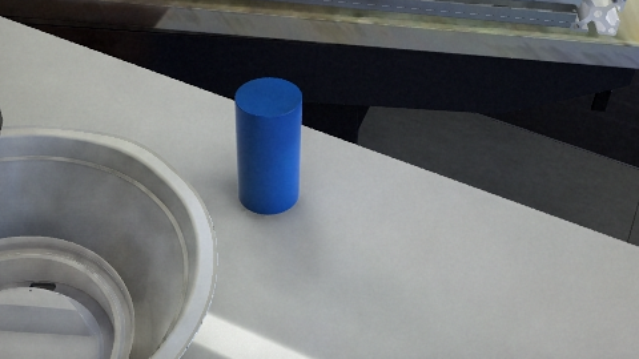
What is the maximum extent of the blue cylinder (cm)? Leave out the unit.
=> 6.6
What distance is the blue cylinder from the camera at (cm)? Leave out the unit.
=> 37.9
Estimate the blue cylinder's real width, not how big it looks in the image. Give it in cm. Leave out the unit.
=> 2.9
